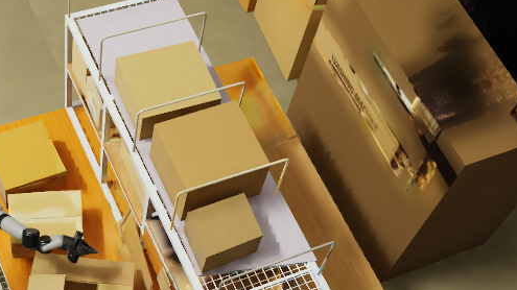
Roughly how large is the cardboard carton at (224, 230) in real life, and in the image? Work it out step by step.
Actual size ≈ 25.4 cm
Edges: (190, 245), (255, 218)
Apparent size = √((255 - 190)² + (245 - 218)²) = 70 px
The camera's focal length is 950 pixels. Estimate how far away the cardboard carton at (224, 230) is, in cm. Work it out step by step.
Distance = focal length · actual size / apparent size = 950 · 25.4 / 70 = 344.7 cm
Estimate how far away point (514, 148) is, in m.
4.210
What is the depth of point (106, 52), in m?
3.804
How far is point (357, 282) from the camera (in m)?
4.197
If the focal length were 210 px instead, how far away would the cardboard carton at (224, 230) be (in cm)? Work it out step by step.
Distance = focal length · actual size / apparent size = 210 · 25.4 / 70 = 76.2 cm
